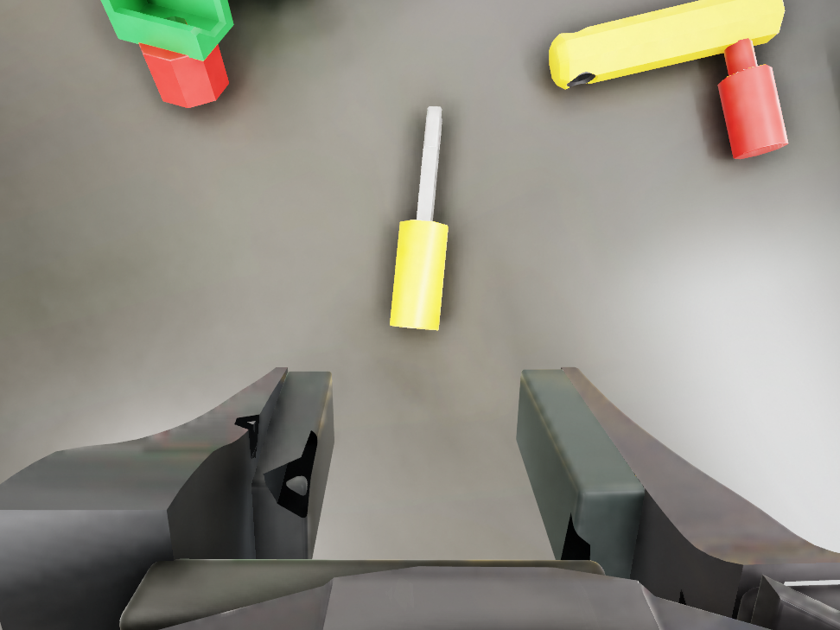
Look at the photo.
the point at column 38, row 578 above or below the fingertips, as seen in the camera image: Below.
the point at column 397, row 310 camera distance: 18.7 centimeters.
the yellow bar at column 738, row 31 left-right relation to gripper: Right.
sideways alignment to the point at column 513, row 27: 3.5 centimeters to the right.
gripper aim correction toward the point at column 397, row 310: 0.8 centimeters to the left and 0.2 centimeters up.
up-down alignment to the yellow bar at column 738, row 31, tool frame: 9.3 centimeters up.
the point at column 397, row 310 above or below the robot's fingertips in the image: Above.
